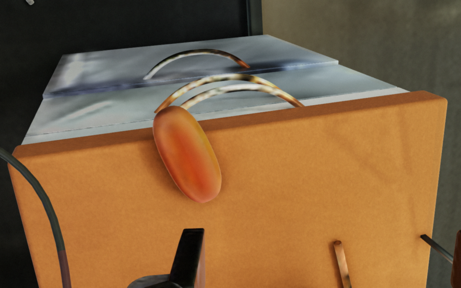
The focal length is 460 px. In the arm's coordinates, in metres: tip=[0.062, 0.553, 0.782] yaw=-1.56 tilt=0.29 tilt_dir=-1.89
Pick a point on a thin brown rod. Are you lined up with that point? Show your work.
Thin brown rod: at (341, 264)
Spot straight below the gripper: (146, 25)
Offset right in the image ≈ 0.131 m
Offset up in the image ≈ -0.180 m
Image right, in the arm's axes = (cos(yaw), sin(yaw)) = (cos(-1.56), sin(-1.56)) = (0.011, -1.000)
Image up, in the arm's axes = (-sin(yaw), cos(yaw)) = (1.000, 0.011)
Move = offset right × image right + offset up × image up = 0.131 × (0.011, -1.000) + (-0.180) × (1.000, 0.011) = (-0.179, -0.133) m
New position = tip + move = (0.062, 0.553) + (-0.179, -0.133) = (-0.117, 0.420) m
Distance to move = √((-0.179)² + (-0.133)²) = 0.223 m
Lined up (within 0.02 m)? 0.223 ≥ 0.02, so no
